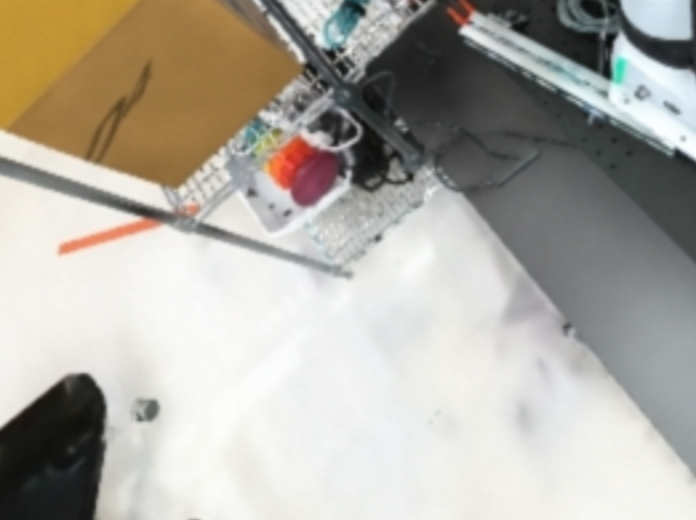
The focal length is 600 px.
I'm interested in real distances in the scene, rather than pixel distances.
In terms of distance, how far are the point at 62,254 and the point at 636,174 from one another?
2.00 meters

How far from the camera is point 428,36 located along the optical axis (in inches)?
35.03

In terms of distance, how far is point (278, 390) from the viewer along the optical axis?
69.03 inches

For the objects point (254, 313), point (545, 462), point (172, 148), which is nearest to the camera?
point (172, 148)

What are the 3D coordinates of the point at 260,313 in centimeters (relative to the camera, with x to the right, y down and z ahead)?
(-24.1, 12.7, 181.9)

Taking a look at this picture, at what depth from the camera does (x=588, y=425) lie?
1393 millimetres

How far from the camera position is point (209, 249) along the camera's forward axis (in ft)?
6.36

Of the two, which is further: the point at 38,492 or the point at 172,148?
the point at 38,492

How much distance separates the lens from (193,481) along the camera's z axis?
182.7cm

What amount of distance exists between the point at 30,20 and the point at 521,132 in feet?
2.07

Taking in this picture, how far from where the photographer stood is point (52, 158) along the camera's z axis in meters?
2.33

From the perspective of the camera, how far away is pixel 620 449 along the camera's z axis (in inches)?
53.51

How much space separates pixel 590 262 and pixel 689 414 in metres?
0.20

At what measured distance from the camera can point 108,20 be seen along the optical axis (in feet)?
2.46

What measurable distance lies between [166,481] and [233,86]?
1292mm

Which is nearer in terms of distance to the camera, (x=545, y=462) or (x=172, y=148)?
(x=172, y=148)

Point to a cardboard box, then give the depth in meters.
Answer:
(212, 46), 0.870 meters

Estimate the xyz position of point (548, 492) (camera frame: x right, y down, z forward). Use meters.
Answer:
(0.453, 0.492, 1.415)
